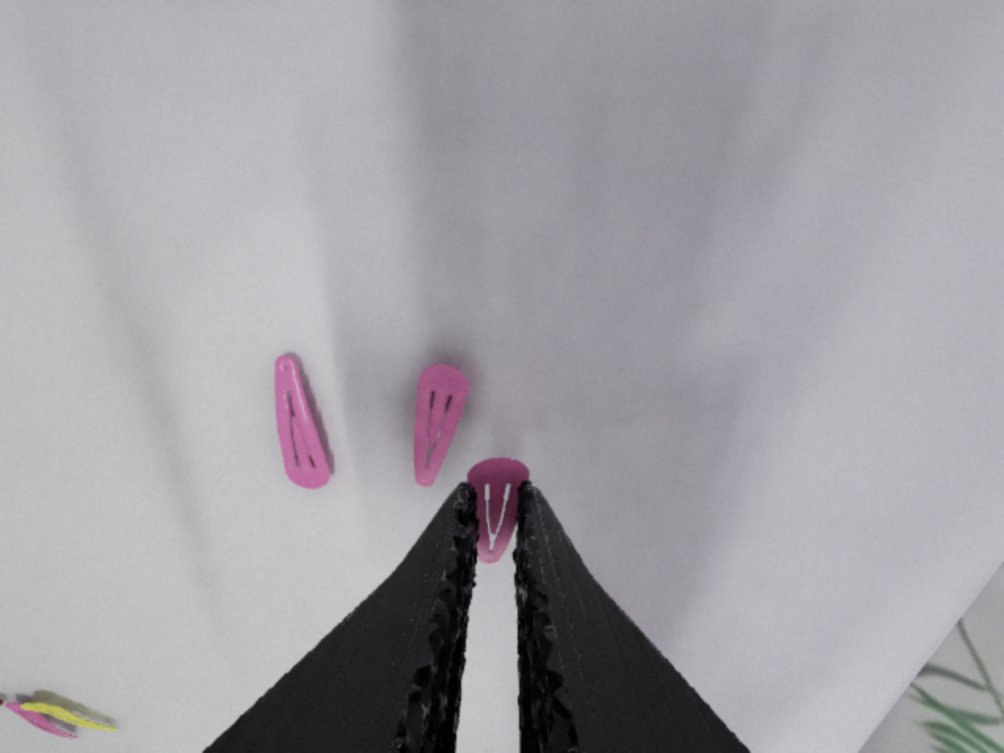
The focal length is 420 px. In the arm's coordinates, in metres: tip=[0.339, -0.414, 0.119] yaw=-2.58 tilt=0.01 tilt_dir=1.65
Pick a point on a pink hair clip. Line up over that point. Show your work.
Pink hair clip: at (308, 446)
Where the gripper would land: (500, 430)
Gap right in the picture ≈ -0.054 m
Gap up in the picture ≈ -0.005 m
Picture right, in the arm's axes = (cos(yaw), sin(yaw)) = (cos(-2.58), sin(-2.58)) = (-0.846, -0.533)
Picture up, in the arm's axes = (-sin(yaw), cos(yaw)) = (0.533, -0.846)
Move = gap right × picture right + gap up × picture up = -0.054 × (-0.846, -0.533) + (-0.005) × (0.533, -0.846) = (0.043, 0.033) m
New position = tip + move = (0.339, -0.414) + (0.043, 0.033) = (0.382, -0.381) m
Length of the move = √(0.043² + 0.033²) = 0.054 m
Already lined up (within 0.02 m)? 0.054 ≥ 0.02, so no
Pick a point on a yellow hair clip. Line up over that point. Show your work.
Yellow hair clip: at (40, 706)
Where the gripper would land: (500, 430)
Gap right in the picture ≈ -0.221 m
Gap up in the picture ≈ -0.179 m
Picture right, in the arm's axes = (cos(yaw), sin(yaw)) = (cos(-2.58), sin(-2.58)) = (-0.846, -0.533)
Picture up, in the arm's axes = (-sin(yaw), cos(yaw)) = (0.533, -0.846)
Move = gap right × picture right + gap up × picture up = -0.221 × (-0.846, -0.533) + (-0.179) × (0.533, -0.846) = (0.092, 0.269) m
New position = tip + move = (0.339, -0.414) + (0.092, 0.269) = (0.431, -0.145) m
Length of the move = √(0.092² + 0.269²) = 0.284 m
Already lined up (within 0.02 m)? 0.284 ≥ 0.02, so no
